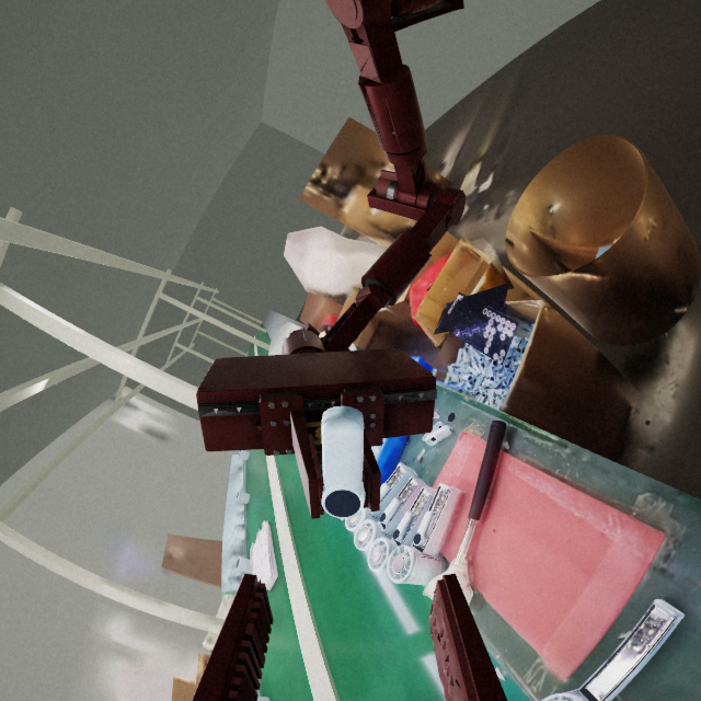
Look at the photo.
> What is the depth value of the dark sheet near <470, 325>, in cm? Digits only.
92.4
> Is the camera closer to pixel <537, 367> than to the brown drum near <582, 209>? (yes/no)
Yes
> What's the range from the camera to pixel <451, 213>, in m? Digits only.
0.551
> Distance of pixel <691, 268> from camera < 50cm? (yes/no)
No
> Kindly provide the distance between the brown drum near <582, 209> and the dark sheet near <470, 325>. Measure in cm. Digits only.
83.3
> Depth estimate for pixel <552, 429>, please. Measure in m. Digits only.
0.745
